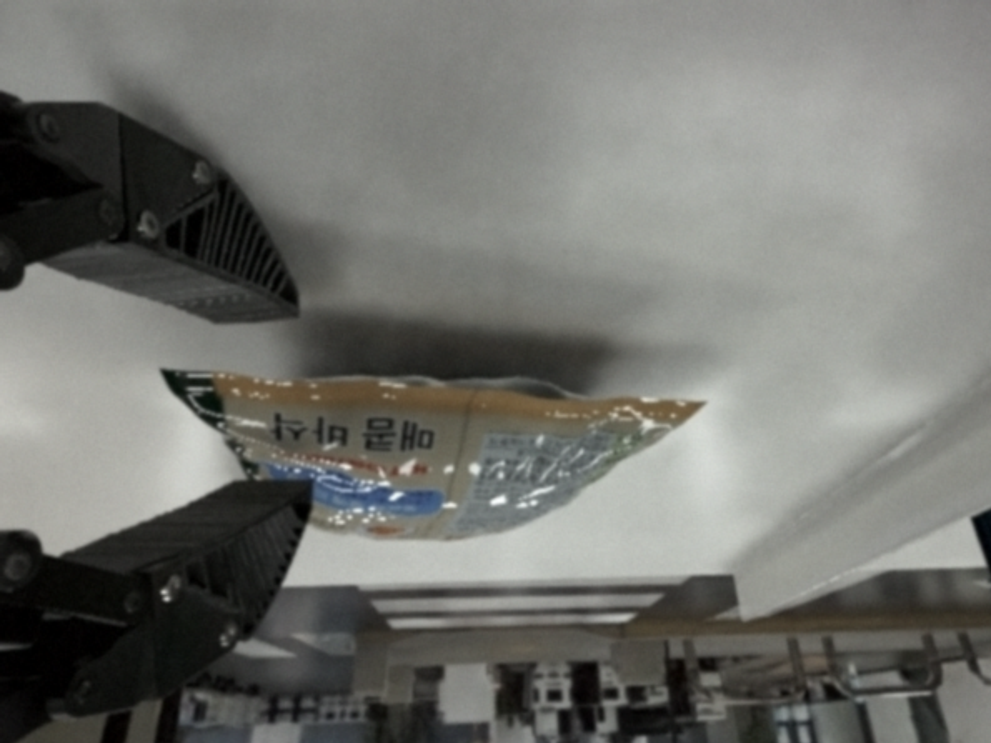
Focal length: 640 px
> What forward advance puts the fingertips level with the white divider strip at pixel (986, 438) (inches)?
4.1 in
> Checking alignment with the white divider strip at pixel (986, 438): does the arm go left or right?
right
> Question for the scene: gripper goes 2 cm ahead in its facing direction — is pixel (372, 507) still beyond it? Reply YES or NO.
YES
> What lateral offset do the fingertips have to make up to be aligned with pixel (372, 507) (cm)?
1.8 cm right
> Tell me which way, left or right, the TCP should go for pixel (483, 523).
right
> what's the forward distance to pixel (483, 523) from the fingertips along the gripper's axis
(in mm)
75 mm
